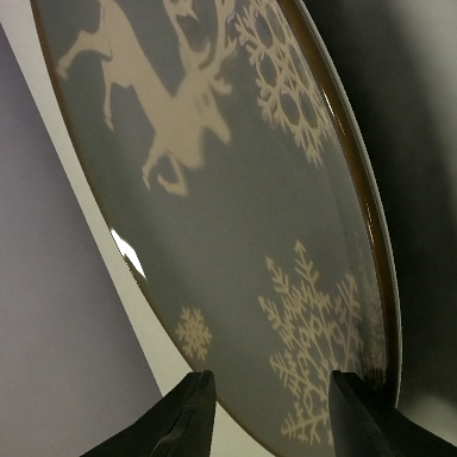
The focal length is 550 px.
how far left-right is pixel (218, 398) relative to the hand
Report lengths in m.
left: 0.023
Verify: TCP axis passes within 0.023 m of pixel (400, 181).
No
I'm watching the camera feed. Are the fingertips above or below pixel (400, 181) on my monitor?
Below
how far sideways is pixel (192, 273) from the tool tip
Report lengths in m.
left: 0.035
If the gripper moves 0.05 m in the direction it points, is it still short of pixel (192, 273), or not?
Yes
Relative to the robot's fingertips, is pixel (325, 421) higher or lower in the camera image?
Lower
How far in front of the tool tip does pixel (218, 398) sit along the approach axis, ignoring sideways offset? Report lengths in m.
0.052
